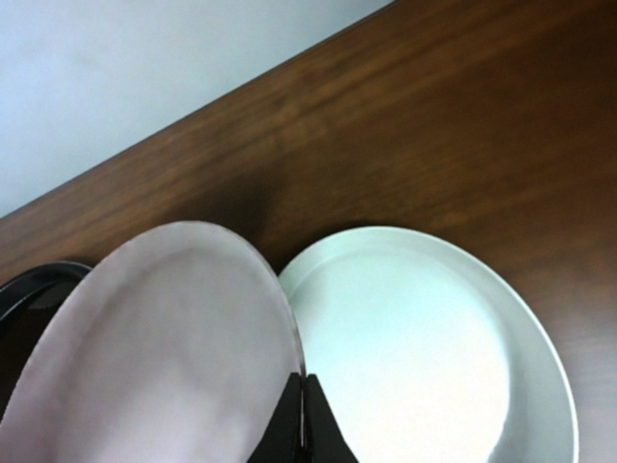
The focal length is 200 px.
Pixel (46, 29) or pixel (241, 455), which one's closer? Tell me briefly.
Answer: Closer: pixel (241, 455)
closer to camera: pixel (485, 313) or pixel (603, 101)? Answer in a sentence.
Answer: Pixel (485, 313) sits closer.
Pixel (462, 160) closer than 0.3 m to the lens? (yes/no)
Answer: Yes
